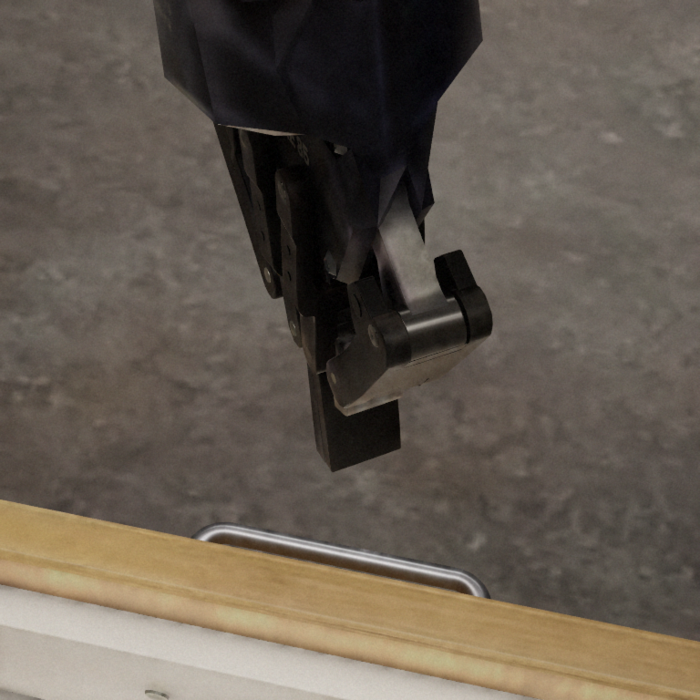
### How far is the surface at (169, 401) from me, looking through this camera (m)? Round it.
About 1.5 m.

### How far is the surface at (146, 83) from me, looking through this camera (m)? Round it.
About 1.6 m.

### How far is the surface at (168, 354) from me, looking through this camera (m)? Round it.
About 1.5 m.

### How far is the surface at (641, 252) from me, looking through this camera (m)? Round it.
About 1.5 m.

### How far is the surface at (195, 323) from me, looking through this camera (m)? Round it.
About 1.5 m.

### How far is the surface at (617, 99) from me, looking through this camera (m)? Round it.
About 1.6 m.

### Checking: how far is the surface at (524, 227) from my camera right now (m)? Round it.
About 1.6 m.

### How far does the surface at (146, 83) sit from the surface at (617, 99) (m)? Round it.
About 0.4 m.

